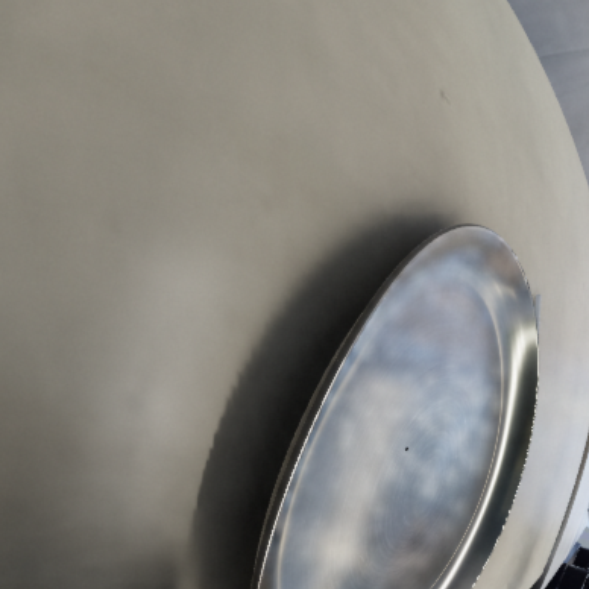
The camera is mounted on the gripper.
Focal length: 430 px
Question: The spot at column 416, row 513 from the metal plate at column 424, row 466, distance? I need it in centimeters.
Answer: 3 cm

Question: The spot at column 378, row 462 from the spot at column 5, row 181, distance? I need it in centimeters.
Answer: 16 cm

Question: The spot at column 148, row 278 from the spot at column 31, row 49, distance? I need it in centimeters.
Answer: 6 cm

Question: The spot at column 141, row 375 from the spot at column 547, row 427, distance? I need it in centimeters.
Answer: 46 cm

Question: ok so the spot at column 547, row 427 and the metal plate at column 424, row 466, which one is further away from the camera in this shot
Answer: the spot at column 547, row 427

